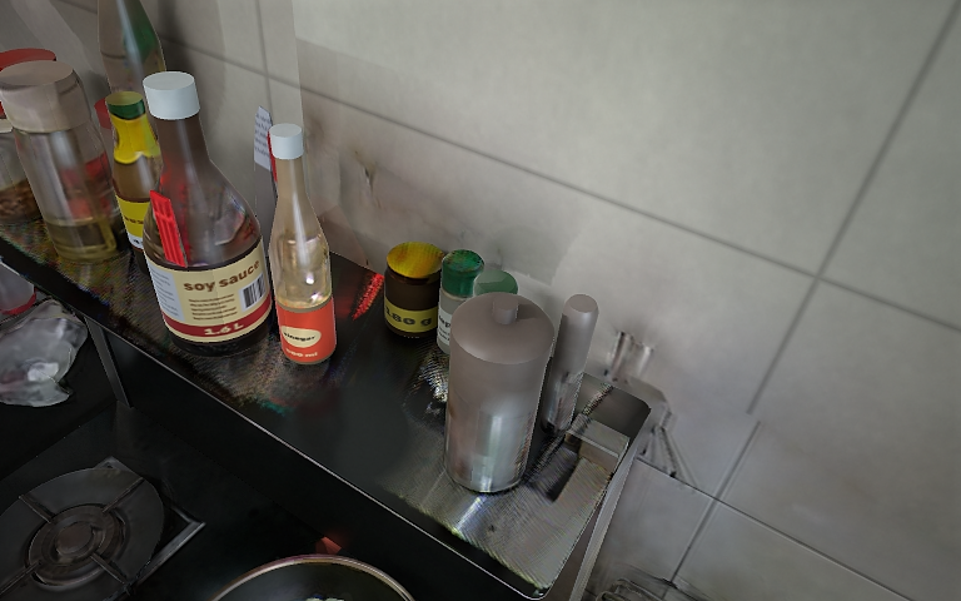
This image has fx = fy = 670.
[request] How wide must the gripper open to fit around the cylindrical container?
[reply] 0.075 m
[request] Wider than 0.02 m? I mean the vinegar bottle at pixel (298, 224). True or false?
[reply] true
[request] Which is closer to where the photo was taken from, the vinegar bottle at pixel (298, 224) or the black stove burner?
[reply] the vinegar bottle
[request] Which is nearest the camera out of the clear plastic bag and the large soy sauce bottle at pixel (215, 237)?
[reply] the large soy sauce bottle
